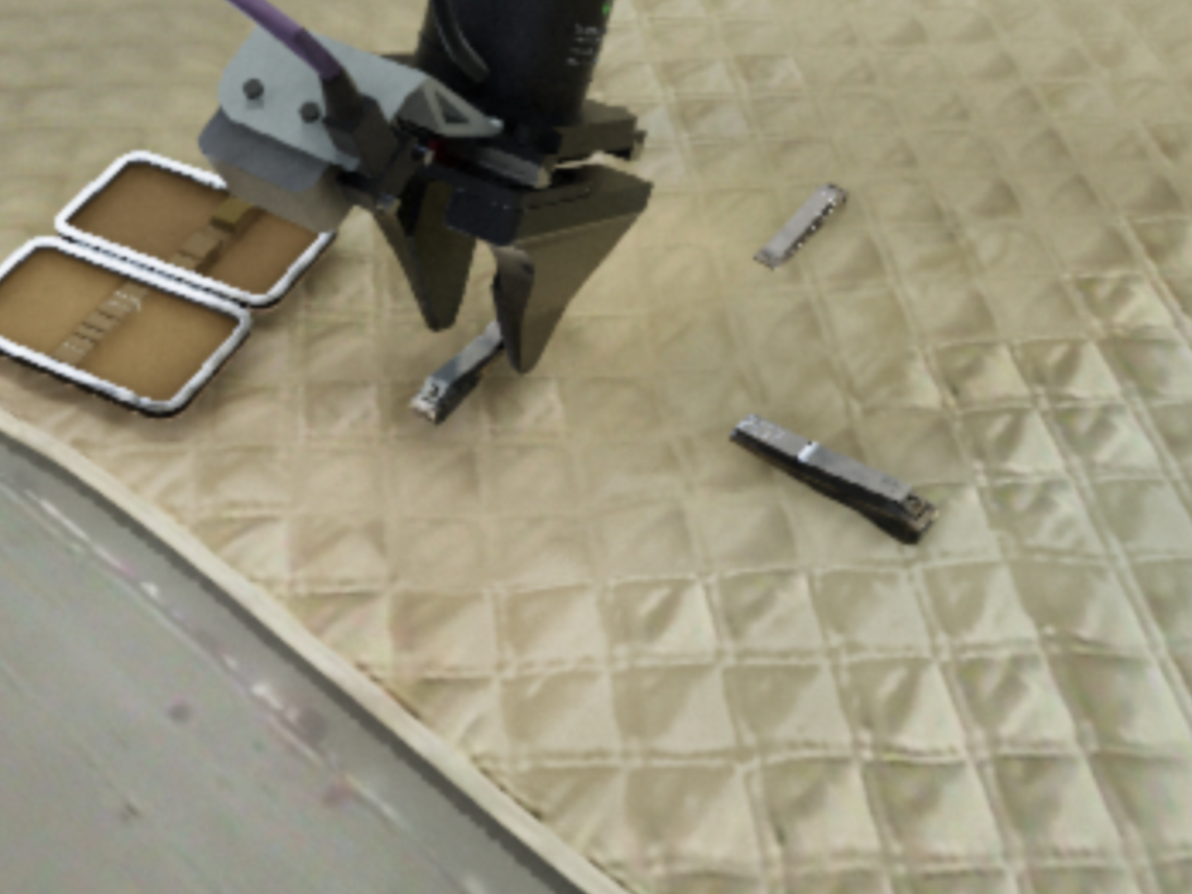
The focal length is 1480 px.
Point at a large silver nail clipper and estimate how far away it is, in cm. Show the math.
Location: (905, 508)
Opposite edges: (744, 417), (931, 529)
Span in pixels = √((931 − 744)² + (529 − 417)²) = 218 px
Actual span ≈ 7.2 cm
Depth = focal length × actual span ÷ span in pixels = 1480 × 7.2 ÷ 218 = 48.9 cm
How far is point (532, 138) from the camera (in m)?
0.430
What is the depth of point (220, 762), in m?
0.443
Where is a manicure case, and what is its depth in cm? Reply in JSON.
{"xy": [142, 327], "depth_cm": 56.1}
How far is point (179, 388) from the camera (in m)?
0.537
